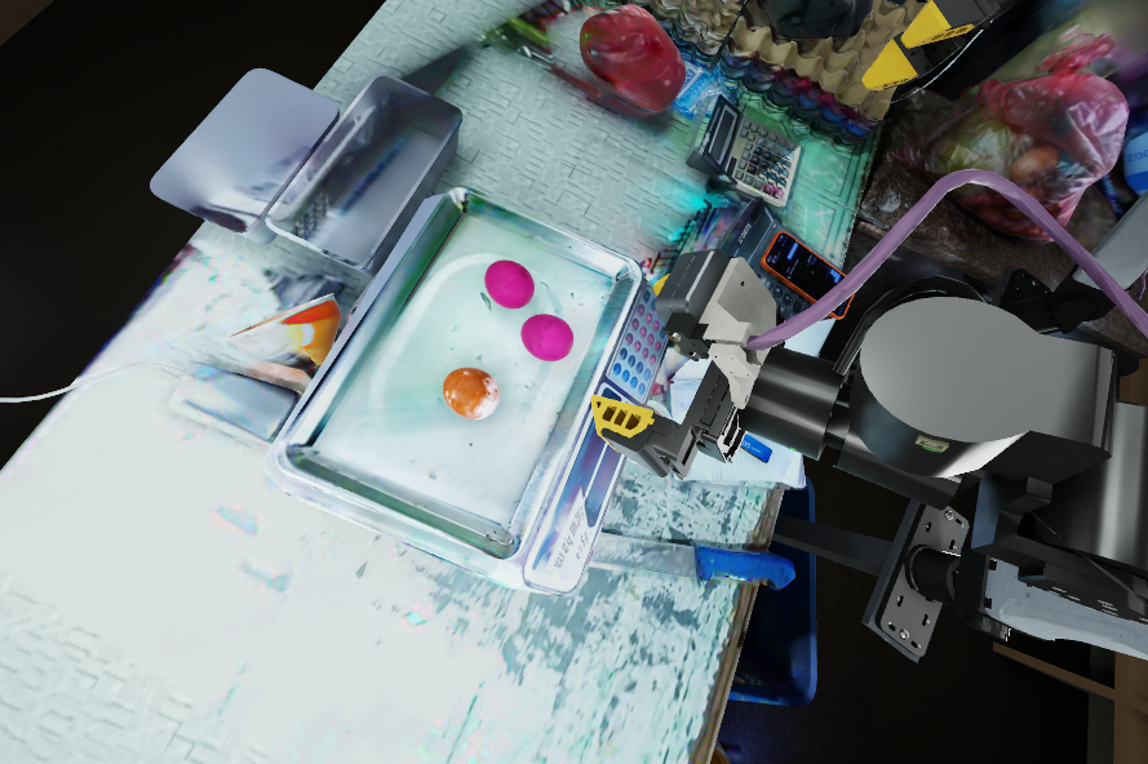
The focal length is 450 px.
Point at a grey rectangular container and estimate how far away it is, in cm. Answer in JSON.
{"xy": [344, 182], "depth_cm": 64.0}
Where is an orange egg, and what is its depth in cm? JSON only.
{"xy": [478, 387], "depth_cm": 38.2}
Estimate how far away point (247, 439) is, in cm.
52.8
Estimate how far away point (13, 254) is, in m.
1.241
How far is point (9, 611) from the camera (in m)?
0.466
